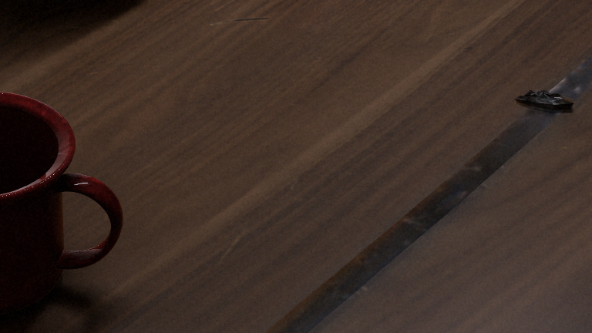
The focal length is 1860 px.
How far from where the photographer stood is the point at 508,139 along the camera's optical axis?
1.084m

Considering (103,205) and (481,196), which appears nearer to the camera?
(103,205)

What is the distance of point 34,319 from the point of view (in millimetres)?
940

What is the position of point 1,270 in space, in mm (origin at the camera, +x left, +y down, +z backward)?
(145, 52, -922)

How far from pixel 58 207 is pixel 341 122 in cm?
21.9

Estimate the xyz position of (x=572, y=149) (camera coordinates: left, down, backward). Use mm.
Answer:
(-160, -10, -1079)

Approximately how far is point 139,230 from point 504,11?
32.1 centimetres

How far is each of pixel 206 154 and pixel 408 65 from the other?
0.156m

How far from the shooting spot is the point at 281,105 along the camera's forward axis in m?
1.101

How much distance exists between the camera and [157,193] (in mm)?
1028

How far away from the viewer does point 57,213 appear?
93.4 cm

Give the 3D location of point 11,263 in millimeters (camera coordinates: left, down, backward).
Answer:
(140, 48, -921)

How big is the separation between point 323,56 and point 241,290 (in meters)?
0.226

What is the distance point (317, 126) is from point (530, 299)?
18.4 cm

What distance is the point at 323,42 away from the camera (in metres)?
1.158

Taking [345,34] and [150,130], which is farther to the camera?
[345,34]

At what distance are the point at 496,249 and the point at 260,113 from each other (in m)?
0.175

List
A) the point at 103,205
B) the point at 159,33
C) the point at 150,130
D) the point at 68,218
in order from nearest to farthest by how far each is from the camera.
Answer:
the point at 103,205 < the point at 68,218 < the point at 150,130 < the point at 159,33

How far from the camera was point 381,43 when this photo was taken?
1159 millimetres

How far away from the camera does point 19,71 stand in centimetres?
111.6

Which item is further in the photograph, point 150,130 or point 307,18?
point 307,18

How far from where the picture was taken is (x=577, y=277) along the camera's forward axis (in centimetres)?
98.7

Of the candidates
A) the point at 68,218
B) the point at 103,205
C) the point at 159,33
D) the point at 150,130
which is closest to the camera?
the point at 103,205
